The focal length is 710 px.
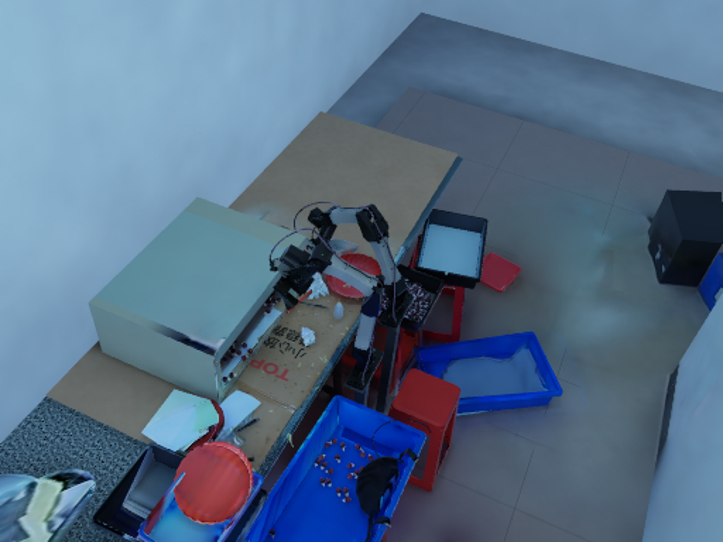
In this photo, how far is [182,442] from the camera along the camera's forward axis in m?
2.39

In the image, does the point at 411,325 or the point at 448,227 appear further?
the point at 448,227

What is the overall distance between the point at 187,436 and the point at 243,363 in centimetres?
38.5

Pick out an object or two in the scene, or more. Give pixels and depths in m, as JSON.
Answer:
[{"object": "white paper sheet", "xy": [230, 410], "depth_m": 2.547}, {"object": "round red container", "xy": [218, 480], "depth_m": 2.235}, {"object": "large grey-green box", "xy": [201, 304], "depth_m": 2.538}]

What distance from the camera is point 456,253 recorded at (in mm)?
3608

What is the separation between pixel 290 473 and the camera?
2531mm

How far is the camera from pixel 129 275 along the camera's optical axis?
2611mm

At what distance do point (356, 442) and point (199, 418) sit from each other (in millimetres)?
645

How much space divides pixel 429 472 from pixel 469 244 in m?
1.19

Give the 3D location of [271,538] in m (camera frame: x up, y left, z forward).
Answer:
(-0.932, 0.312, 2.486)

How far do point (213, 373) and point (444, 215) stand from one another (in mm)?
1699

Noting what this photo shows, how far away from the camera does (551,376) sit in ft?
11.54

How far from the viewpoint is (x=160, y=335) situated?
243.6cm

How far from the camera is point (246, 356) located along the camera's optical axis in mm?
2711

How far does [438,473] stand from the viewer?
3233 millimetres

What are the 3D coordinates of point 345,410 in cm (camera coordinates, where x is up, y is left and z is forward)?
(-54.0, 6.3, 277.1)

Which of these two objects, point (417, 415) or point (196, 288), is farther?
point (417, 415)

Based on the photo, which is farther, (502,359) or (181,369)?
(502,359)
